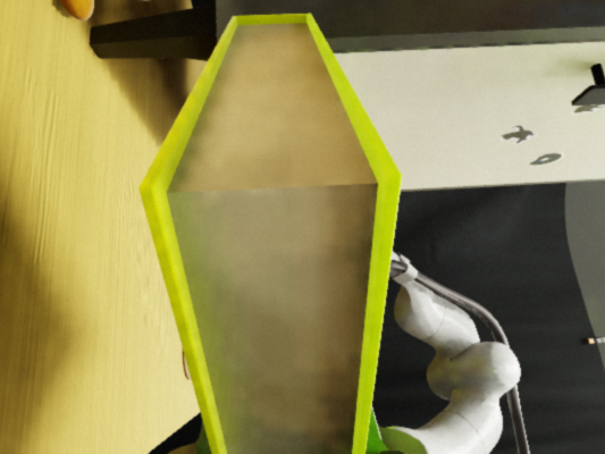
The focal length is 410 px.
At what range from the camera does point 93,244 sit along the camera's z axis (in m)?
0.345

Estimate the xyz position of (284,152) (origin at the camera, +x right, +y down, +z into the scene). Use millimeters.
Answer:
(-3, -14, 79)

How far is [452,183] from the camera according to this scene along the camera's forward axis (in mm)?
708

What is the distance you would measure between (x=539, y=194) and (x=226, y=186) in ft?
6.016

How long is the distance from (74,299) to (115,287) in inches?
2.97

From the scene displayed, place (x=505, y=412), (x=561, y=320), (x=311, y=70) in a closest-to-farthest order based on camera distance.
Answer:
(x=311, y=70) → (x=505, y=412) → (x=561, y=320)

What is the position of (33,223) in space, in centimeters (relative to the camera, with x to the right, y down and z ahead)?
(-17.2, -0.3, 26.3)

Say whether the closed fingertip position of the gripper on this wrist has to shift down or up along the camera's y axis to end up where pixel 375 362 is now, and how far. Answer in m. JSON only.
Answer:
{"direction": "up", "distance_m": 0.035}

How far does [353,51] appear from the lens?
1.191 feet

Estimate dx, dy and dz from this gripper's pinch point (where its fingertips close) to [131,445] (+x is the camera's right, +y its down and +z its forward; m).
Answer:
(-0.160, 0.148, 0.247)

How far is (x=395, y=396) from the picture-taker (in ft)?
4.705

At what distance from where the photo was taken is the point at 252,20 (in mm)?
205

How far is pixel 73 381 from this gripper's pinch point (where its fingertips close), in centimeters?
22.5

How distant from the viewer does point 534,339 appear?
5.034 feet

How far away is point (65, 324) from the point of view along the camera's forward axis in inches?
11.55

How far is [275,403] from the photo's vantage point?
0.332 feet

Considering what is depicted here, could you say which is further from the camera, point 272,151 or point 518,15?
point 518,15

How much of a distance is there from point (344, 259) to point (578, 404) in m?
1.794

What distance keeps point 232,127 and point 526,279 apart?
1756mm

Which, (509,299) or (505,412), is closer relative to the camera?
(505,412)

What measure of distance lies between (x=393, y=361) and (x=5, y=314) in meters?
1.436

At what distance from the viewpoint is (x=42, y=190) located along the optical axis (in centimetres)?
27.6

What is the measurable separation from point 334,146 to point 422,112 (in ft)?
1.406

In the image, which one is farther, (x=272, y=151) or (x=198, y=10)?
(x=198, y=10)

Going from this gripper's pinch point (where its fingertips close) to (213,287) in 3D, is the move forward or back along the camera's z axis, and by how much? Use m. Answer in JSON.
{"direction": "back", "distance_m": 0.071}

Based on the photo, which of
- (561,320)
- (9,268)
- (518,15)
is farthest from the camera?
(561,320)

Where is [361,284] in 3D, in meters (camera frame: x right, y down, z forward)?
(0.011, 0.011, 0.081)
